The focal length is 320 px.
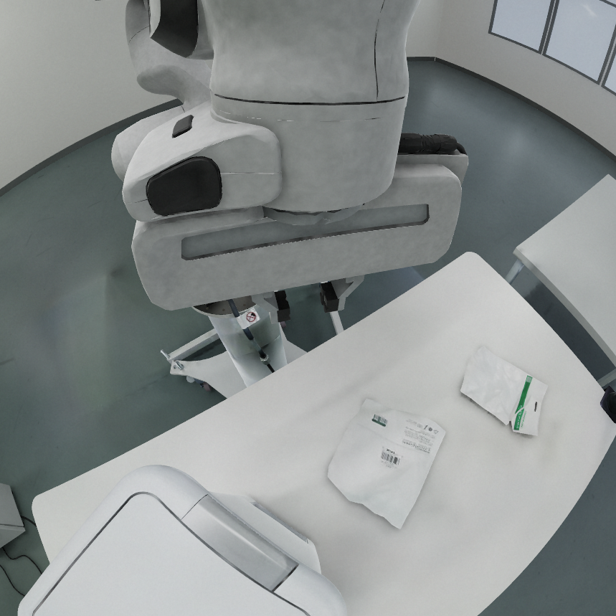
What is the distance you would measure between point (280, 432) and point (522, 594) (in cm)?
138.2

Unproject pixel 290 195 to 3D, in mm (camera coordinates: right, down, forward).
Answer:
(-7, -44, 121)

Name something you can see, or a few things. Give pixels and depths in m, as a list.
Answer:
- white plastic bag (393, 467): 0.470 m
- control box (6, 496): 0.882 m

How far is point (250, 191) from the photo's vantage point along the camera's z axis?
119 millimetres

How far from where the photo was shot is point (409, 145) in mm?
151

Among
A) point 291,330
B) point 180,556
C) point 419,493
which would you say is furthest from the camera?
point 291,330

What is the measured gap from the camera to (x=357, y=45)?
3.13 inches

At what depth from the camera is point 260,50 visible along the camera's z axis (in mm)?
81

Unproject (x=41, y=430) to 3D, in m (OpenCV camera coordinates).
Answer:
(-1.354, 0.635, 1.173)

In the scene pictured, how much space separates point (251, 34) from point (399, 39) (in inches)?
2.09

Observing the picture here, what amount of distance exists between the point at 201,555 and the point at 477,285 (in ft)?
2.417

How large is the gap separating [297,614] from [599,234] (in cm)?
132.7

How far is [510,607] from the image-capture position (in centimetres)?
72.9

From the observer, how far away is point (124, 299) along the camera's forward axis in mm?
1606

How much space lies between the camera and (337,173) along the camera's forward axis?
11.5 cm

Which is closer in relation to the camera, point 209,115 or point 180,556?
point 209,115

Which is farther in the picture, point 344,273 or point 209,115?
point 344,273

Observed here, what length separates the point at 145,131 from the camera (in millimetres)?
369
